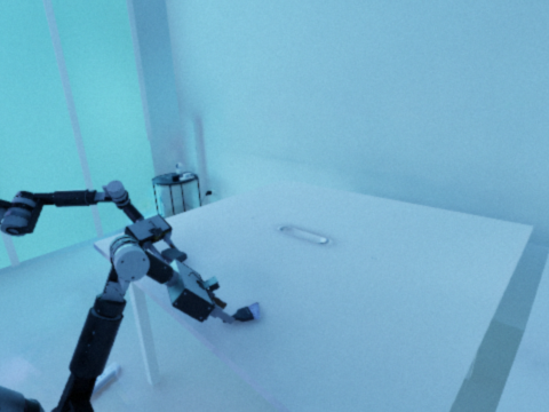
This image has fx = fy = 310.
Between the point at (14, 221) and the small black brush at (254, 309), which is nearer the lens?
small black brush at (254, 309)
Would the point at (81, 357) be more than 70 centimetres from the camera in this shot? (yes/no)
No.
Is the point at (178, 285) less than 30 centimetres away from where the picture was taken? (yes/no)
No.
